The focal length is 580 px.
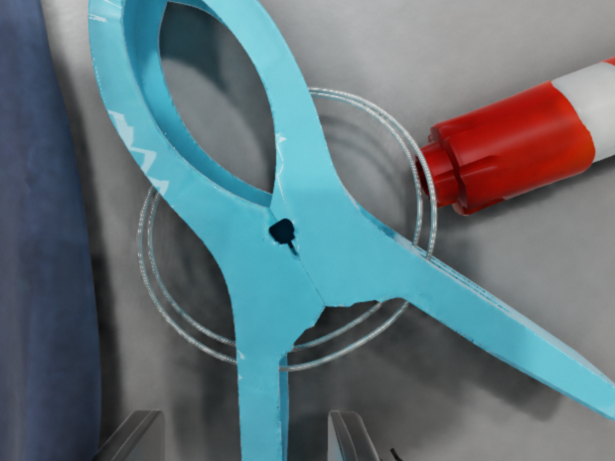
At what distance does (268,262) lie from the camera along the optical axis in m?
0.10

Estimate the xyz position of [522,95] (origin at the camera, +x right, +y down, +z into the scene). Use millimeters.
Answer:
(40, -25, 109)

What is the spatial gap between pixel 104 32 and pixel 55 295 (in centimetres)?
5.2

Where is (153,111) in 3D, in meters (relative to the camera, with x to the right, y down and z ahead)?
(-0.032, -0.025, 0.119)

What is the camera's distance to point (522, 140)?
10.4cm

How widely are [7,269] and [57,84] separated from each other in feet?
0.13

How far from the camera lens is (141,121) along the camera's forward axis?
3.87 inches

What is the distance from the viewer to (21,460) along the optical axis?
114 mm

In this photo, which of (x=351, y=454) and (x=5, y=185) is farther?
(x=5, y=185)

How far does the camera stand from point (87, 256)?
0.12 metres

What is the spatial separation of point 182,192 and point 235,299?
0.84 inches

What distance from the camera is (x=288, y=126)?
0.10 m

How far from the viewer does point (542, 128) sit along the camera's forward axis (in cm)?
10.4

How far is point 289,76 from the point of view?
0.10 metres

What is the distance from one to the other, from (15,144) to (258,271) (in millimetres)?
56
